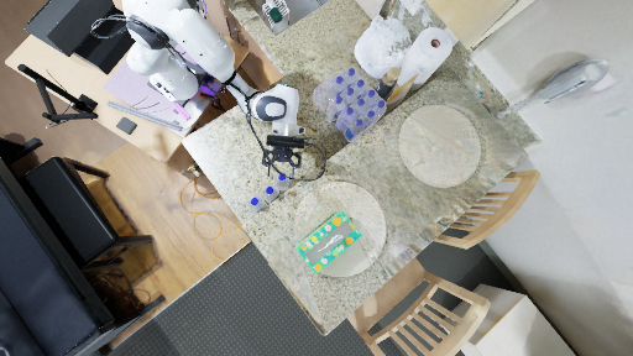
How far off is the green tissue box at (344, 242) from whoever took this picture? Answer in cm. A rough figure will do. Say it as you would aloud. One hundred eighteen centimetres
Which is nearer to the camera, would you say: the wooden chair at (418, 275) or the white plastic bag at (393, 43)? The white plastic bag
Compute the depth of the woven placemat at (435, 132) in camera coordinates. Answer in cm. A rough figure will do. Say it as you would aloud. One hundred forty centimetres
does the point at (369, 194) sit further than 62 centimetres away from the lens Yep
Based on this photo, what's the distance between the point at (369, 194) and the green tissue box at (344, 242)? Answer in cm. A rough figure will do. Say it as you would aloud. Twenty-five centimetres
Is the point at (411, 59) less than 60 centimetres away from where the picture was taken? Nope
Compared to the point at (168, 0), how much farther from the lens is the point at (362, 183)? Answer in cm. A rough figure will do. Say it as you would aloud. Forty-seven centimetres
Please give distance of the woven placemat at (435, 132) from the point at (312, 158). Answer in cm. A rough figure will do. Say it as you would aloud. Fifty-six centimetres
